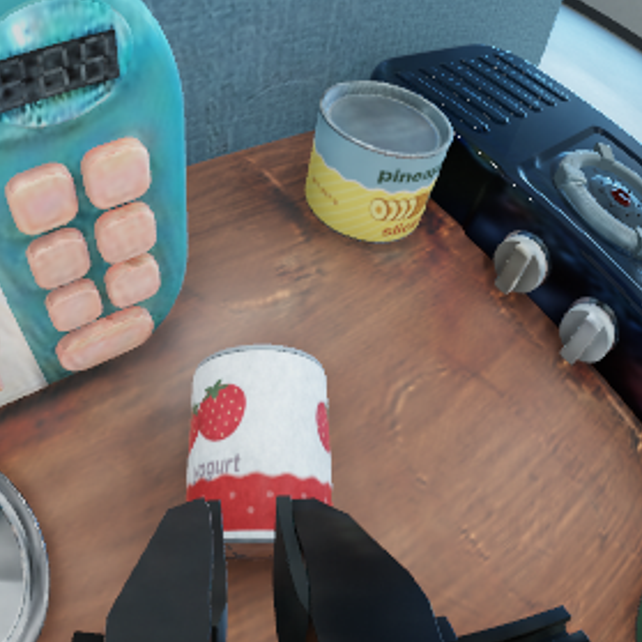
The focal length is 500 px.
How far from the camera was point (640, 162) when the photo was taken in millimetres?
284

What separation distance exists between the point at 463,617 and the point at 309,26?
0.292 meters

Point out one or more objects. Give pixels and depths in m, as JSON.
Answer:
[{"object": "yellow pineapple can", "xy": [353, 171], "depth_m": 0.216}, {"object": "stove knob", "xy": [525, 263], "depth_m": 0.223}]

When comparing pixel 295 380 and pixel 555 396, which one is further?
pixel 555 396

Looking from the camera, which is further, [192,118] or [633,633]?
[192,118]

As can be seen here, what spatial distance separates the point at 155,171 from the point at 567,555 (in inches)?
8.17

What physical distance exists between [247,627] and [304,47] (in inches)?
11.13

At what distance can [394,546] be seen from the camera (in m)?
0.167

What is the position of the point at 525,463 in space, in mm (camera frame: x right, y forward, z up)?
(88, 194, -61)

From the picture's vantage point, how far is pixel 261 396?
0.465ft

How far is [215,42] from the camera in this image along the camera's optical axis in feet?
0.721

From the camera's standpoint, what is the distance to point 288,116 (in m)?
0.294

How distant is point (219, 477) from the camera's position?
13.0 centimetres

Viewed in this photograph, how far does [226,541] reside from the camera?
0.394ft

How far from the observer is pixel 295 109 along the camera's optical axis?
0.293 meters

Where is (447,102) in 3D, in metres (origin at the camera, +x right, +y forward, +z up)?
(0.078, 0.264, 0.122)

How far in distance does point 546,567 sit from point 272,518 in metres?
0.122

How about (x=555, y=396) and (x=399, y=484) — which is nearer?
(x=399, y=484)
